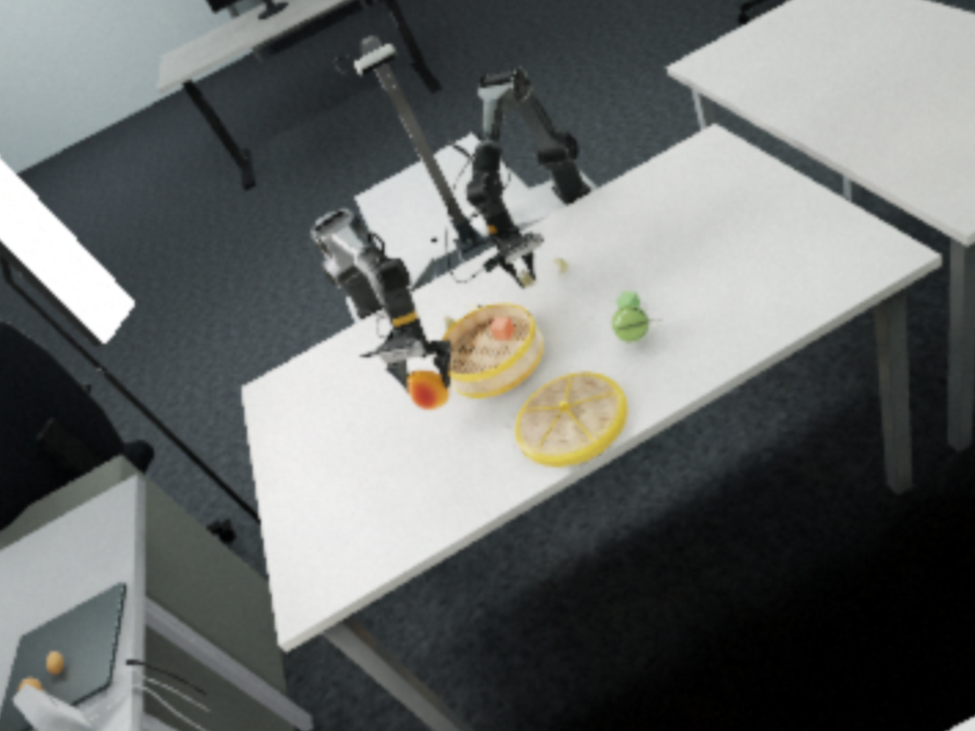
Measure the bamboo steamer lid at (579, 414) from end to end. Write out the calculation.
Real size ≈ 21.6 cm
Opposite edges: (519, 445), (623, 393)
Size in the image = √((623 - 519)² + (445 - 393)²) = 116 px
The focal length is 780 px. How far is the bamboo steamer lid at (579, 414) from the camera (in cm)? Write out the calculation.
Depth = focal length × real size / size in the image = 780 × 21.6 / 116 = 145.2 cm
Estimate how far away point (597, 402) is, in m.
1.455
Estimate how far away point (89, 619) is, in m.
1.581
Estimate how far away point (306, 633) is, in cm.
136.5
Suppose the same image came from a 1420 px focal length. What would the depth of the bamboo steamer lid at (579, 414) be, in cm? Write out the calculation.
Depth = focal length × real size / size in the image = 1420 × 21.6 / 116 = 264.4 cm
